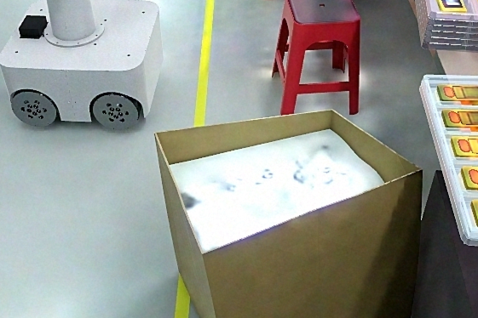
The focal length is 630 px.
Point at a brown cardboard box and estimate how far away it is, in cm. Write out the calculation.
Pixel: (338, 271)
Opposite edges: (175, 255), (420, 217)
Span in pixels = √((420 − 175)² + (255 − 217)²) = 248 px
Physical span ≈ 70.5 cm
Depth = focal length × physical span ÷ span in pixels = 630 × 70.5 ÷ 248 = 179.1 cm
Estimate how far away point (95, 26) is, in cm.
261.2
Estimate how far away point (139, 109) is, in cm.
255.1
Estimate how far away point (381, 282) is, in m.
1.741
